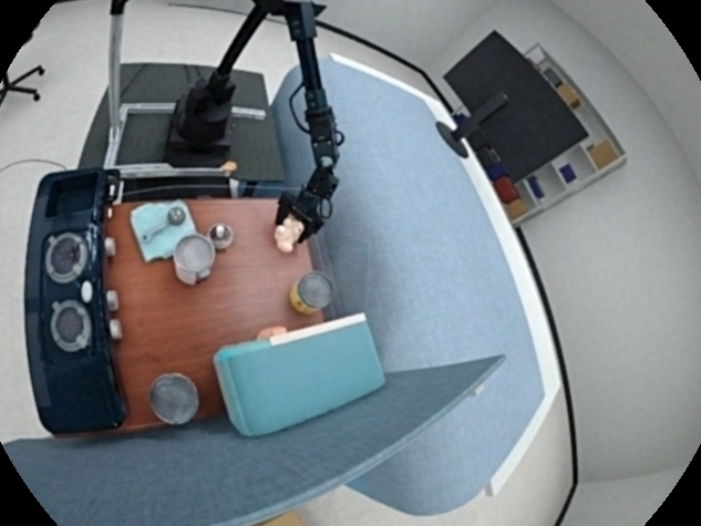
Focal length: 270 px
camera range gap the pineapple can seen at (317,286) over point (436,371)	13.4 cm.
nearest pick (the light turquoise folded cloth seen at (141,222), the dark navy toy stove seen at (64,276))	The dark navy toy stove.
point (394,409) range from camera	23.9 cm.
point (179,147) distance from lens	48.1 cm.
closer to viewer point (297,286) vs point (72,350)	Point (72,350).
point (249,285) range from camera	45.3 cm.
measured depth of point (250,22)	27.5 cm.
